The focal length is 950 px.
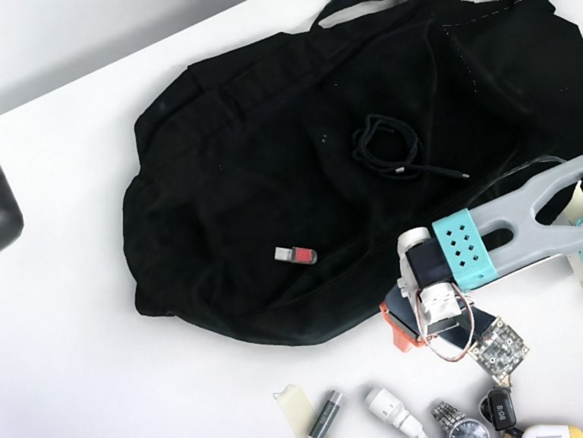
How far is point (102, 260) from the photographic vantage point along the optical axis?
0.971m

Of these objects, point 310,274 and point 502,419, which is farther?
point 310,274

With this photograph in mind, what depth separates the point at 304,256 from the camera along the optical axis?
91.9 centimetres

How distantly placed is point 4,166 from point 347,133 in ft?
1.216

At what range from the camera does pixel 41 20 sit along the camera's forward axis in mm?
1241

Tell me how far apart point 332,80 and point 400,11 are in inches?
4.39

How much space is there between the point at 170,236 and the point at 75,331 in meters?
0.144

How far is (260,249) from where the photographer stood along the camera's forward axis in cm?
93.5

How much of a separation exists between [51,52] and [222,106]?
389 mm

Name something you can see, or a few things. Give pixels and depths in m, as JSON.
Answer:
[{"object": "grey battery", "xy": [320, 430], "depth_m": 0.870}, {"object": "white dropper bottle", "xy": [388, 411], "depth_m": 0.859}, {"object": "black coiled cord", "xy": [361, 151], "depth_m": 0.946}, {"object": "silver wristwatch", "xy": [460, 430], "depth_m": 0.852}, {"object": "usb stick", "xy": [310, 256], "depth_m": 0.919}]

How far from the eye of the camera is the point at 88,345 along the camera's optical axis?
941 millimetres

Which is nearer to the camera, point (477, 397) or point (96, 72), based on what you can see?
point (477, 397)

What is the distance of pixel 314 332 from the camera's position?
0.872m

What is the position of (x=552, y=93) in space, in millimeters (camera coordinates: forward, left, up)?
(909, -249, 120)

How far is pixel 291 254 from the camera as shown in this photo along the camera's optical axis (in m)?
0.924

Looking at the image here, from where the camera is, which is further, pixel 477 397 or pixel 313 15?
pixel 313 15

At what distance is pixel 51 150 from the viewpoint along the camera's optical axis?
1.023 m

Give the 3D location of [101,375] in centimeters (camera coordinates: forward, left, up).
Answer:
(92.9, 18.5, -15.2)
